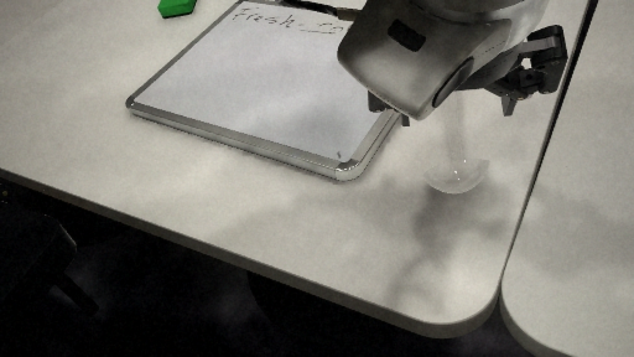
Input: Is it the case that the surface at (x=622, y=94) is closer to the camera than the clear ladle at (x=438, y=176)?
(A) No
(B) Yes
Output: A
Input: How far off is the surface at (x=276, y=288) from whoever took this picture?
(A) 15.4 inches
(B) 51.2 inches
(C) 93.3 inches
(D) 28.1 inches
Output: B
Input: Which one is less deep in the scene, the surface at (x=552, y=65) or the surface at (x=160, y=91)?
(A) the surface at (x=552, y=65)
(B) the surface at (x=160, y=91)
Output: A
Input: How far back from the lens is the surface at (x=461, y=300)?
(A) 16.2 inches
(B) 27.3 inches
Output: A
